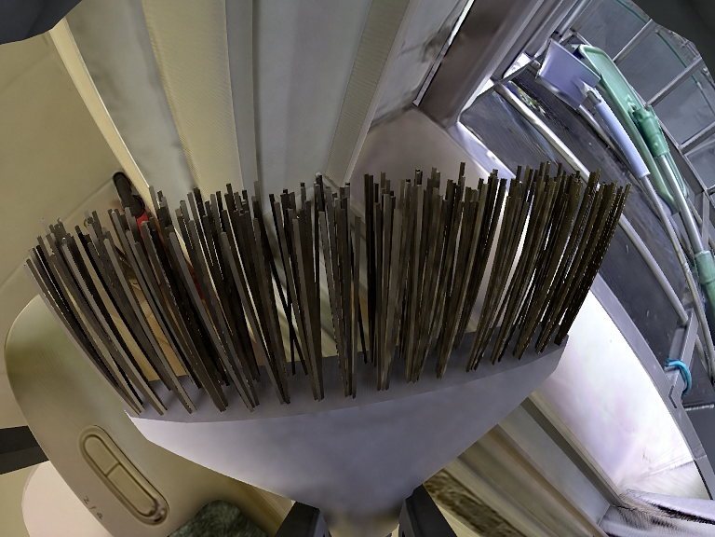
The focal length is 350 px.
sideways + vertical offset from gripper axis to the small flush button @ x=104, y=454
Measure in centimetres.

You'd move 23.7 centimetres to the left and 15.1 centimetres down.

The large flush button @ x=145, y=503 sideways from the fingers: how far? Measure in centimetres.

19.7 centimetres to the left, more or less.

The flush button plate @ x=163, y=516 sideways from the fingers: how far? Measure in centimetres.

18.0 centimetres to the left, more or less.

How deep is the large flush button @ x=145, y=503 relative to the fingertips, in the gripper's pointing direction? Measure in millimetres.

Still 100 millimetres.

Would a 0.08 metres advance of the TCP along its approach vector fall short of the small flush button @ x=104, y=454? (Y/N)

Y

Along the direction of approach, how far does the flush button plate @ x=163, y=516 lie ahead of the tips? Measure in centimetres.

The flush button plate @ x=163, y=516: 9.7 centimetres.

